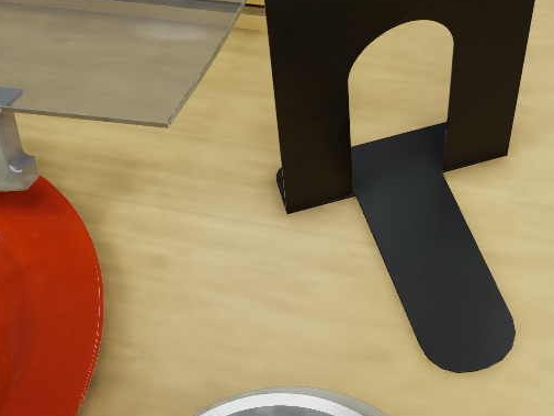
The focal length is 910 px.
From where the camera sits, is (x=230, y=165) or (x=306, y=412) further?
(x=230, y=165)

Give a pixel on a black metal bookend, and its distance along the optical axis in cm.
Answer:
[384, 173], 47.9 cm

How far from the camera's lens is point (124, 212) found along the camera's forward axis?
0.484 metres

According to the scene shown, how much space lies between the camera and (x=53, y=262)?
44.7 cm

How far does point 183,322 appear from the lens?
438 mm

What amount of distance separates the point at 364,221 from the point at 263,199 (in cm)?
5.5

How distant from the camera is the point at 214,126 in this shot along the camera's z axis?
20.30 inches

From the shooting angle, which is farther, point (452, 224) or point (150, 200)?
point (150, 200)

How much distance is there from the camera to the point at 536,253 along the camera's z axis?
1.450 feet

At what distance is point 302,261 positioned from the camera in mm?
453

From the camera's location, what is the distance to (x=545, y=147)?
1.581ft

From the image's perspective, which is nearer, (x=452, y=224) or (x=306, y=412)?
(x=306, y=412)

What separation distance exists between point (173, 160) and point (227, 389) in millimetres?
145

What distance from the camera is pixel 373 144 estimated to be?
0.492 meters

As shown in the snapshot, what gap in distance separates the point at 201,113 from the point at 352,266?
0.138 meters

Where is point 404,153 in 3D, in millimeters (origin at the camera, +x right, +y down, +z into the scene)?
(68, -29, 486)

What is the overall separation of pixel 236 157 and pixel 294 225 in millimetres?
58

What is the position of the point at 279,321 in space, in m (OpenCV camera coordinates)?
(0.001, 0.054, 0.433)
